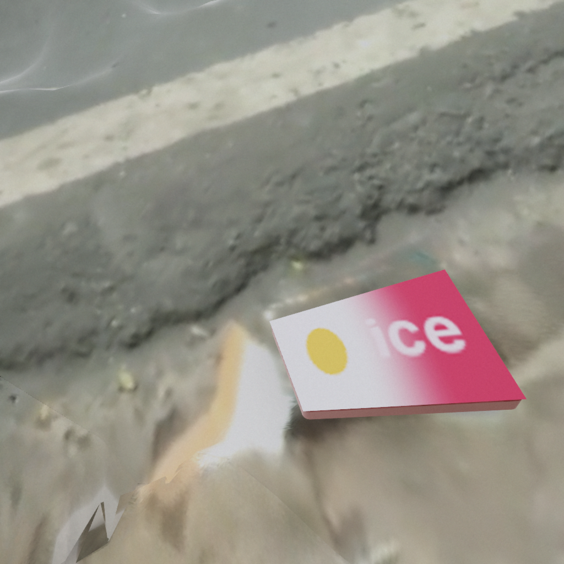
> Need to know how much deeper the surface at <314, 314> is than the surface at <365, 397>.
2.7 inches
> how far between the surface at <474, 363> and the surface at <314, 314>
4.9 inches
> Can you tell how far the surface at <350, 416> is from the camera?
13.1 inches
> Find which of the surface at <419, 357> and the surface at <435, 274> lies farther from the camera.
the surface at <435, 274>
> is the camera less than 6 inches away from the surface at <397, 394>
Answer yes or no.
no
